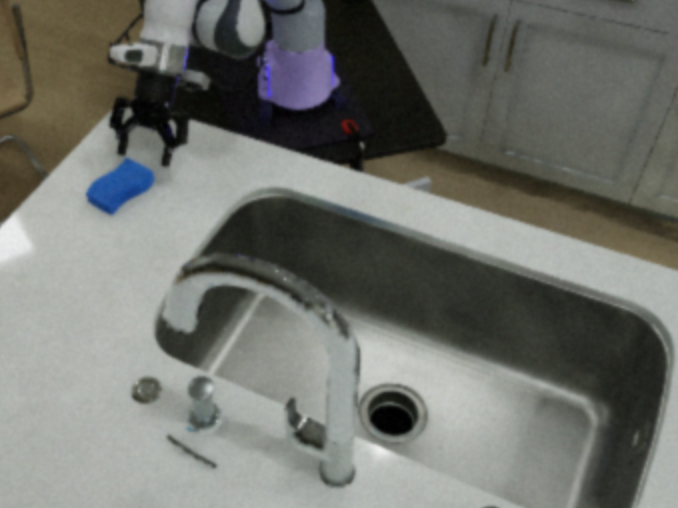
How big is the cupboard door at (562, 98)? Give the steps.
Actual size ≈ 47.5 cm
Opposite edges: (494, 84), (663, 121)
Size in the image = sqrt((663 - 494)^2 + (121 - 84)^2) = 173 px
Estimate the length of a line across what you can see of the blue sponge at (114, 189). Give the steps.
Actual size ≈ 12.1 cm
Opposite edges: (93, 205), (145, 167)
Size in the image = sqrt((145 - 93)^2 + (205 - 167)^2) = 64 px
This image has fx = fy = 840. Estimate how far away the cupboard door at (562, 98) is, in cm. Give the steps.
Distance = focal length * actual size / size in the image = 840 * 47.5 / 173 = 230.6 cm
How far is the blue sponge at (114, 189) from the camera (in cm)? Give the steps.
Distance = focal length * actual size / size in the image = 840 * 12.1 / 64 = 158.8 cm
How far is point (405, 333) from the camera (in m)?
1.582
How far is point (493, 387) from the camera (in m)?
1.502
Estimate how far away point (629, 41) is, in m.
2.225
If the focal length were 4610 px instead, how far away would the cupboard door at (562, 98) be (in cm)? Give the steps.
Distance = focal length * actual size / size in the image = 4610 * 47.5 / 173 = 1265.8 cm
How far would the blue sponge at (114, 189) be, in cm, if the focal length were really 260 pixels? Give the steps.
Distance = focal length * actual size / size in the image = 260 * 12.1 / 64 = 49.2 cm
